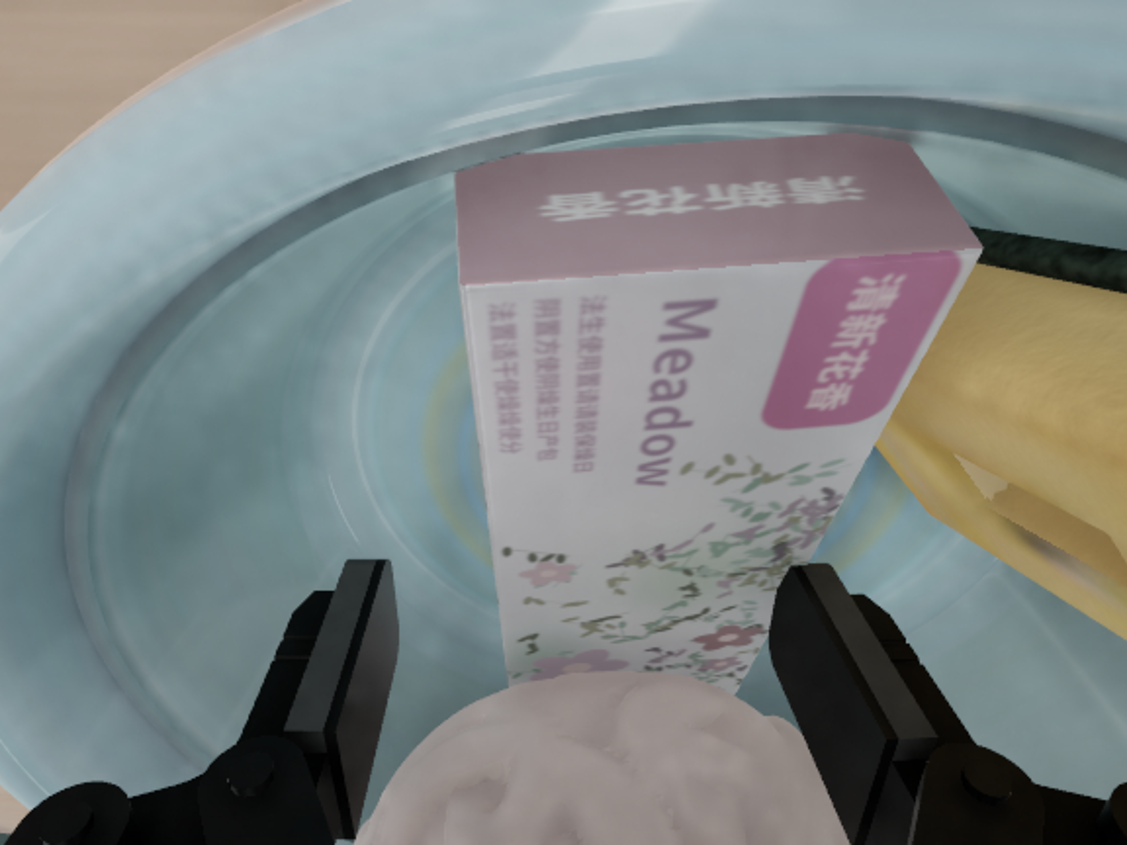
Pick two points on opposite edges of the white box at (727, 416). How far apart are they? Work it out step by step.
Real span: about 5.1 cm
Endpoints: (477, 433), (895, 406)
Span in pixels = sqrt((895 - 477)^2 + (433 - 406)^2) = 419 px
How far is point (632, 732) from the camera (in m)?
0.132
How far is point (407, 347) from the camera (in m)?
0.157
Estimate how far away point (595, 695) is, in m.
0.145
